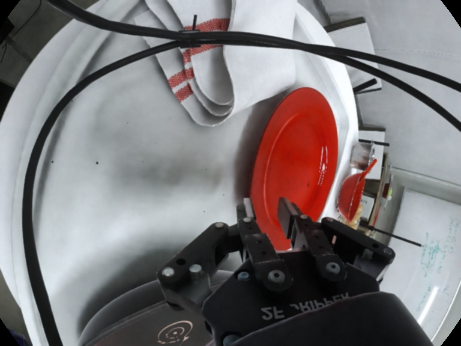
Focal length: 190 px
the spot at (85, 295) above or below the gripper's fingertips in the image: Below.
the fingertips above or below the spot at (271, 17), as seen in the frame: Below.
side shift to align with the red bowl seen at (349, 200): 29.0 cm to the right.
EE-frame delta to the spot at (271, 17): 1.3 cm to the right, 19.6 cm up and 3.9 cm forward.
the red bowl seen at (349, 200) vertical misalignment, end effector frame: 11.6 cm down.
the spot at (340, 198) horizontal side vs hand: Right.
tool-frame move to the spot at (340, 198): 28.1 cm to the right, 12.2 cm down and 27.1 cm forward.
